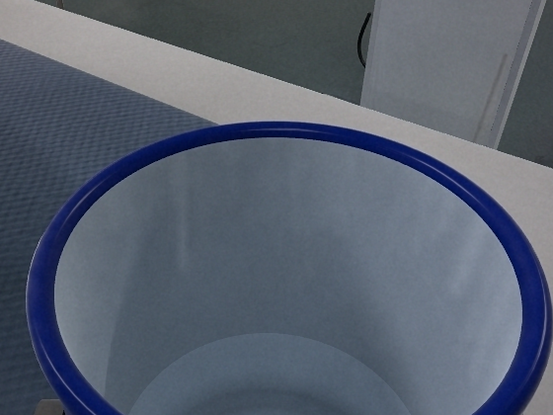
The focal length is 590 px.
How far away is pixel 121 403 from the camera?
0.404ft

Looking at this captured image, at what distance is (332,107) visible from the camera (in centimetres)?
42.2

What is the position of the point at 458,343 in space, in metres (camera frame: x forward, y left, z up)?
(0.107, -0.032, -0.024)

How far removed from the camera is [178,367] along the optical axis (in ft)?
0.468

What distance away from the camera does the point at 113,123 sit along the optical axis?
35.3 centimetres

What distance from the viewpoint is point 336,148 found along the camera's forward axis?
0.113m

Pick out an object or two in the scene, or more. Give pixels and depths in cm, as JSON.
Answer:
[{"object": "blue cup", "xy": [298, 381], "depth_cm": 15.9}]

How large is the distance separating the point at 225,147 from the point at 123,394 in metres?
0.057

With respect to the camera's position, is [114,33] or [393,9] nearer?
[114,33]

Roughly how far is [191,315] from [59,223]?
0.177 ft

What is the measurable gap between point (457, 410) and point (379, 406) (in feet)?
0.131

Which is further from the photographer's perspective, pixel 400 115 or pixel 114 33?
pixel 400 115

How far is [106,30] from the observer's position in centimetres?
51.9

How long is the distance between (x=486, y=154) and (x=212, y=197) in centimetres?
30.0

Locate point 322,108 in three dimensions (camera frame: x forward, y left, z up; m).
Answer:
(0.421, -0.032, 0.069)

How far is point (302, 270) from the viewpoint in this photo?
134 millimetres

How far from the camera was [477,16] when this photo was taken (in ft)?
3.994

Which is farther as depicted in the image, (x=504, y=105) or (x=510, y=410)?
(x=504, y=105)
